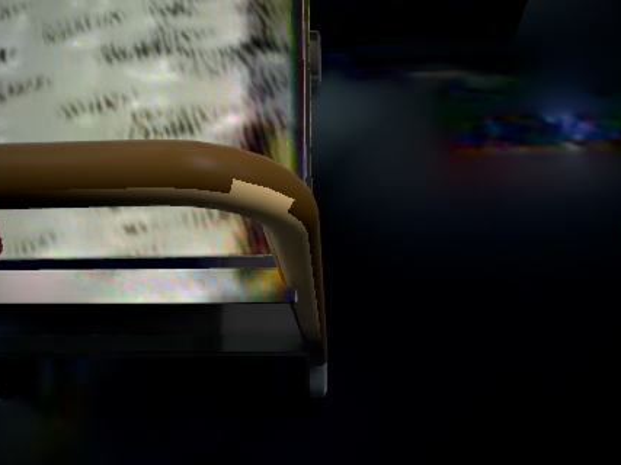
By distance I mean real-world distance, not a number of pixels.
the spot at 618,157 → the spot at 429,305 length: 15.6 inches
depth to the spot at 245,272: 11.5 inches
proximity winner the spot at 137,442 vs the spot at 618,157: the spot at 137,442
larger camera distance the spot at 243,225 or the spot at 429,305: the spot at 429,305
